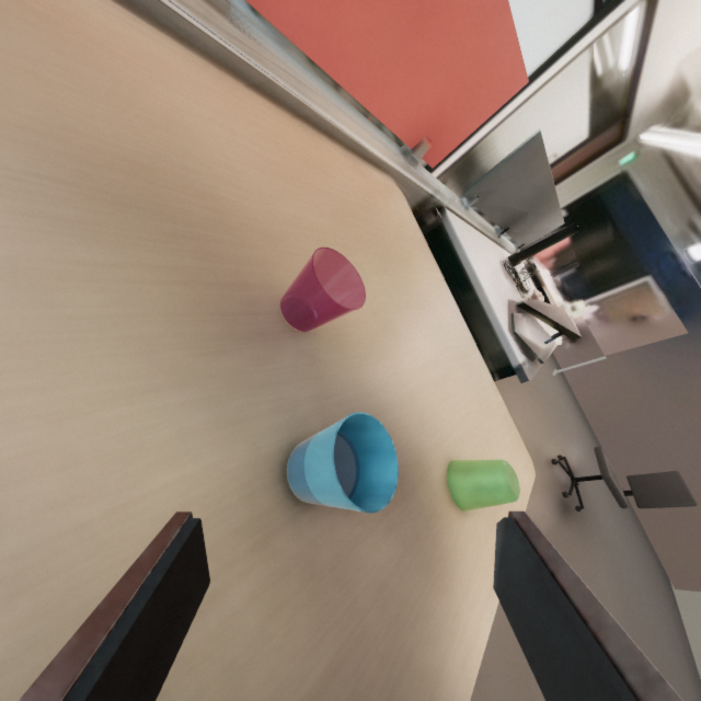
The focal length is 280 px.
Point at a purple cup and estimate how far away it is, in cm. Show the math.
Position in the image: (307, 303)
Opposite edges: (300, 331), (350, 262)
Apparent size = √((350 - 300)² + (331 - 262)²) = 85 px
Real size ≈ 10.0 cm
Distance from the camera = focal length · real size / apparent size = 280 · 10.0 / 85 = 32.9 cm
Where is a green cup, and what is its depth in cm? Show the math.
Position in the image: (466, 478)
Opposite edges: (482, 460), (484, 508)
Apparent size = √((484 - 482)² + (508 - 460)²) = 48 px
Real size ≈ 6.8 cm
Distance from the camera = focal length · real size / apparent size = 280 · 6.8 / 48 = 39.7 cm
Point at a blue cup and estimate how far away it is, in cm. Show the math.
Position in the image: (348, 449)
Opposite edges: (292, 450), (398, 468)
Apparent size = √((398 - 292)² + (468 - 450)²) = 108 px
Real size ≈ 9.8 cm
Distance from the camera = focal length · real size / apparent size = 280 · 9.8 / 108 = 25.4 cm
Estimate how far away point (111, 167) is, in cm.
26.5
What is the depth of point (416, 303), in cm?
62.8
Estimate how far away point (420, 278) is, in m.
0.70
